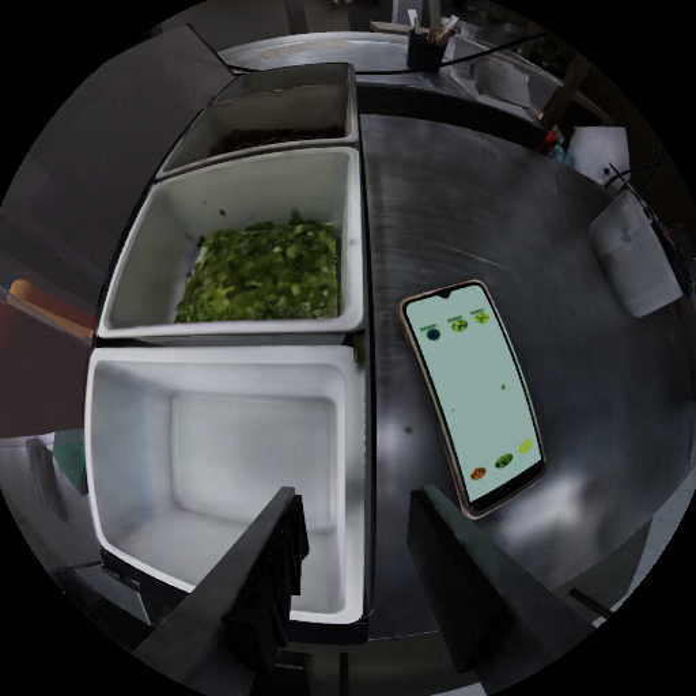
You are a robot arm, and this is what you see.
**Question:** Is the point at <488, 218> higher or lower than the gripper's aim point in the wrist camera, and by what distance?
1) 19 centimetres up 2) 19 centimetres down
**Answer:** 1)

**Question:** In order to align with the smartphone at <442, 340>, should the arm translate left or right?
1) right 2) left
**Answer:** 1)

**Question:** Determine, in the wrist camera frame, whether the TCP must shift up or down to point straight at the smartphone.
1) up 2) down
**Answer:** 1)

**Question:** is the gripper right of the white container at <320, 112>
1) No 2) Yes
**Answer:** 2)

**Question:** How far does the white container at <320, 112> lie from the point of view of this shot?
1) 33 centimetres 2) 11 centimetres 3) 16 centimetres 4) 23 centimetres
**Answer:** 3)

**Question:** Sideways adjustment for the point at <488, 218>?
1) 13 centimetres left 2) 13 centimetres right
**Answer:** 2)

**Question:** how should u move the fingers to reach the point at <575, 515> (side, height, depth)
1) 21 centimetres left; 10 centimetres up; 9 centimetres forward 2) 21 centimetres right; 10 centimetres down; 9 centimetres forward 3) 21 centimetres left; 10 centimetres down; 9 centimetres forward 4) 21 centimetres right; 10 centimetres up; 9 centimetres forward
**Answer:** 2)

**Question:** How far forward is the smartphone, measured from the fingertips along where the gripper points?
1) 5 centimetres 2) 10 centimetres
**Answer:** 2)

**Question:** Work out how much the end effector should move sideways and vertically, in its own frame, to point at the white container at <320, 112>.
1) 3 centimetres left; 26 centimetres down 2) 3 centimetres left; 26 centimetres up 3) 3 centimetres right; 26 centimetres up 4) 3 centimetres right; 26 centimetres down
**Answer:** 2)

